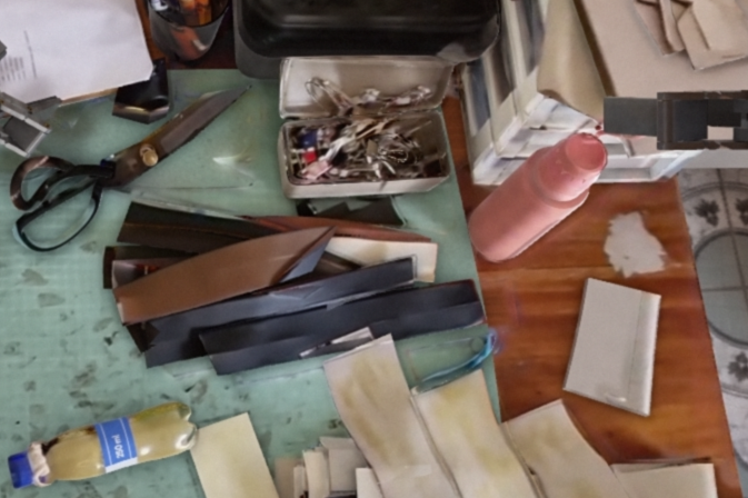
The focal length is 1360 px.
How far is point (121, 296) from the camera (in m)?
1.346
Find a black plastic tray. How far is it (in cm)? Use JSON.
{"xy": [447, 13], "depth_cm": 134.2}
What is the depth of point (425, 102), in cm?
141.8
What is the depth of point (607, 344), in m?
1.414
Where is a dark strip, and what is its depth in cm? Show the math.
Position in the image: (247, 337)
Edges: (206, 353), (479, 299)
Span in the image = √((479 − 206)² + (353 − 299)²) = 278 px
True span ≈ 29.1 cm
Depth = focal length × true span ÷ span in the image = 1360 × 29.1 ÷ 278 = 142.4 cm
